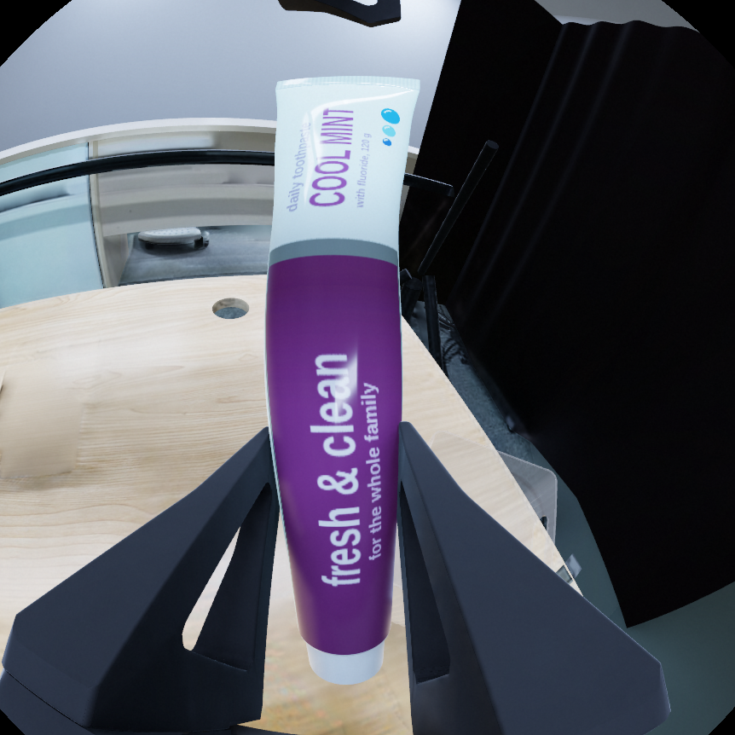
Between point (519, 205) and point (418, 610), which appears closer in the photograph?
point (418, 610)

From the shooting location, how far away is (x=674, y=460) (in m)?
0.718

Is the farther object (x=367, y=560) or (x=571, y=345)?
(x=571, y=345)

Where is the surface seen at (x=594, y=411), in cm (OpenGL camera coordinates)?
(80.6, -14.4, -99.4)

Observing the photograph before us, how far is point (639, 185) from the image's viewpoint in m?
0.677

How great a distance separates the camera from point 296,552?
7.3 centimetres

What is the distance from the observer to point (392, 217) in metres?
0.080

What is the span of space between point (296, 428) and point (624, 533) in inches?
52.03

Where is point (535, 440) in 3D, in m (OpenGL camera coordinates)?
(0.690, -0.290, -1.231)

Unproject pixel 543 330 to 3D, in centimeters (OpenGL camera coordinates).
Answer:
(64.2, 14.2, -110.8)

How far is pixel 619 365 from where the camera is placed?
90.5 cm

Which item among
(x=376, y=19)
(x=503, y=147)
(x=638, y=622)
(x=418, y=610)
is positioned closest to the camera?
(x=418, y=610)

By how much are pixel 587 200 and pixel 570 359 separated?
0.565 metres

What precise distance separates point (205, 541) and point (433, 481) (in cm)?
3.9

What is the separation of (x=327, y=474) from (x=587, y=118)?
1.445 metres

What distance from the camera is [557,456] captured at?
1.150 m

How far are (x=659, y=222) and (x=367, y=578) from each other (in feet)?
3.681

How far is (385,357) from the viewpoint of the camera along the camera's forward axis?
7.7cm

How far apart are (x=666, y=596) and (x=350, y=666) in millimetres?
1287

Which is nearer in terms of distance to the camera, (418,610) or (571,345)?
(418,610)

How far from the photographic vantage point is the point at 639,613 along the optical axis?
0.657m

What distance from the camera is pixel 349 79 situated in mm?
81

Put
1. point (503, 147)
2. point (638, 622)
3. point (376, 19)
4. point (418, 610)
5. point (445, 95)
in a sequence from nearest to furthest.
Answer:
1. point (418, 610)
2. point (376, 19)
3. point (638, 622)
4. point (445, 95)
5. point (503, 147)
